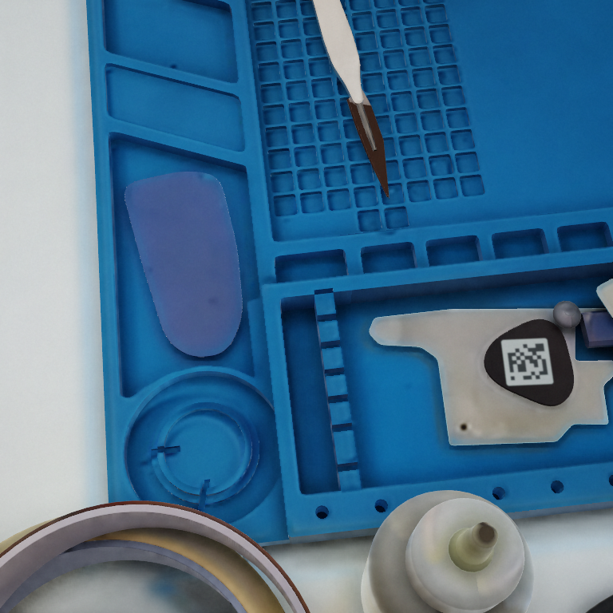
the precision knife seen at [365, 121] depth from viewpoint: 29.8 cm
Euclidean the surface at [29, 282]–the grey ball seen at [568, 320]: 15.5 cm
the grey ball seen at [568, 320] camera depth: 26.8 cm
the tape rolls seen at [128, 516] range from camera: 21.2 cm
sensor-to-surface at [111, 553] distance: 23.5 cm
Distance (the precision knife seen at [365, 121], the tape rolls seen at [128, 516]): 14.5 cm
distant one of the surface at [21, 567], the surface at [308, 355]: The surface at [308, 355]
